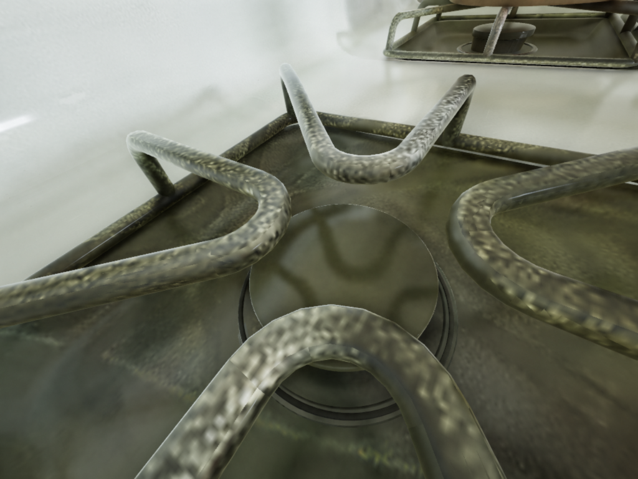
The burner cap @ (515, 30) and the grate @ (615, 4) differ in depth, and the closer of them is the grate.
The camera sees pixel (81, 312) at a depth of 4 inches.
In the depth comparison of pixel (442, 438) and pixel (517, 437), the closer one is pixel (442, 438).
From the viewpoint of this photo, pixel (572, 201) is 4 inches away.
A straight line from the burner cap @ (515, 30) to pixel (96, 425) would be 18 inches long.
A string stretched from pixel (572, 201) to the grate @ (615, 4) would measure 9 inches.
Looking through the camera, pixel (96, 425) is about 3 inches away.
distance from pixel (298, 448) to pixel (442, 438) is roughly 2 inches
